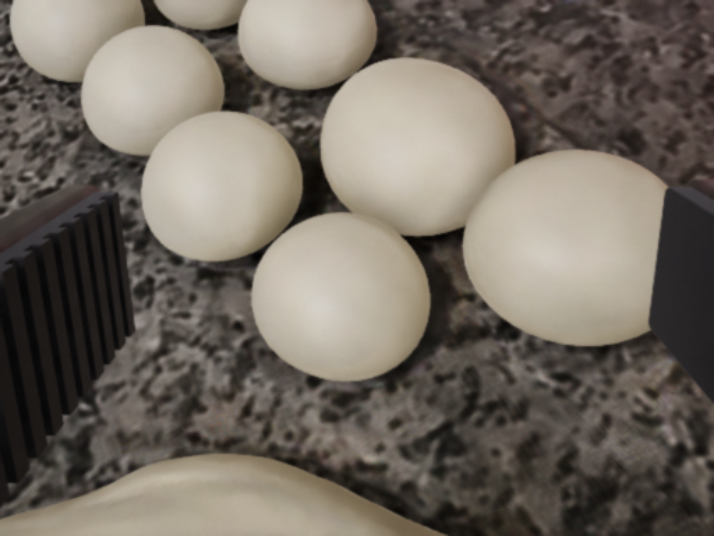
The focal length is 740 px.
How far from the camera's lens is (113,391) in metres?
0.229

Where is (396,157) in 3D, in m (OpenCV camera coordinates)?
(0.012, -0.034, 0.223)

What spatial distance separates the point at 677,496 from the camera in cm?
19.8

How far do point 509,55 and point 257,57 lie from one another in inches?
3.94

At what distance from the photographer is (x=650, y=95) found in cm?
27.6

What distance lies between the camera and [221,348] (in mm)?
234

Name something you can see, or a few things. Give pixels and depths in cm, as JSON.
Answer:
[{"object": "dough ball", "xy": [580, 257], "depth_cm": 19.8}]

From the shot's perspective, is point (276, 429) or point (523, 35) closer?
point (276, 429)

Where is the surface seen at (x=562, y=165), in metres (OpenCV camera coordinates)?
(0.060, -0.030, 0.214)

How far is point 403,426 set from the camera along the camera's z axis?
0.706 feet

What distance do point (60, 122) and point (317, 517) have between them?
19.9cm

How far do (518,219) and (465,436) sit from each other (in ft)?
0.209

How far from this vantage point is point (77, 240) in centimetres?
8.5

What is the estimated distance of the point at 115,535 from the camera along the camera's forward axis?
18.1cm

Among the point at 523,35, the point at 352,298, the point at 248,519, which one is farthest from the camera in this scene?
the point at 523,35

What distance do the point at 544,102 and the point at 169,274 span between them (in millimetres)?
152

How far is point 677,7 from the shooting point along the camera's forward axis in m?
0.300

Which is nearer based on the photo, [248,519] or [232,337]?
[248,519]
